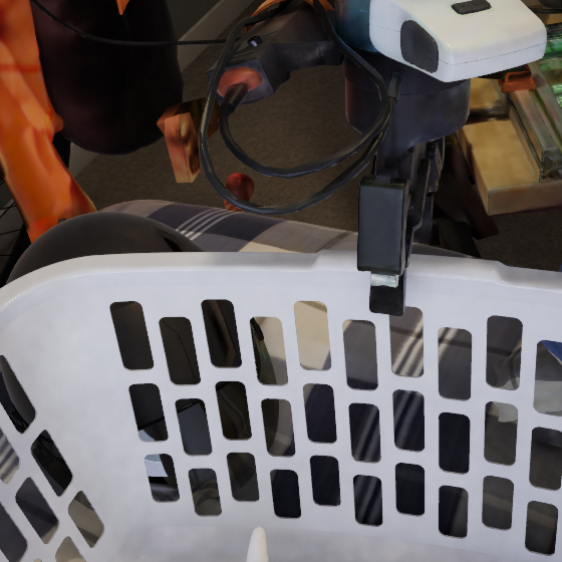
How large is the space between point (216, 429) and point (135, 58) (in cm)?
74.2

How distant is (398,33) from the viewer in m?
0.57

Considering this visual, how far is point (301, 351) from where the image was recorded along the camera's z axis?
98.8cm

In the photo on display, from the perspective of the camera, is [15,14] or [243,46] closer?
[243,46]

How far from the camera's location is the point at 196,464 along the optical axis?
83.1 cm

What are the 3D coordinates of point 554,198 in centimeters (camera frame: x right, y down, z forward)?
(27.0, -8.2, 104.9)

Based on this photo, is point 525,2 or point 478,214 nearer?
point 478,214

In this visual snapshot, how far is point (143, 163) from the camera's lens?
8.128 feet

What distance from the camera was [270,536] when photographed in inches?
33.64

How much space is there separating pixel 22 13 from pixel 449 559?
2.834 ft

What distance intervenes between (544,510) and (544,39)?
1.373 ft

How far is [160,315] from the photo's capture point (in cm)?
76.3

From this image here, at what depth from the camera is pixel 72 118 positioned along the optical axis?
1436mm

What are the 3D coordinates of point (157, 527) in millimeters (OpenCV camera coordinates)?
(-101, 201, 866)

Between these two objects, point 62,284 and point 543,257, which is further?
point 543,257

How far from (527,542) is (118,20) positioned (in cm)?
85.9

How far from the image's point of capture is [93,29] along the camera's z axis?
4.405ft
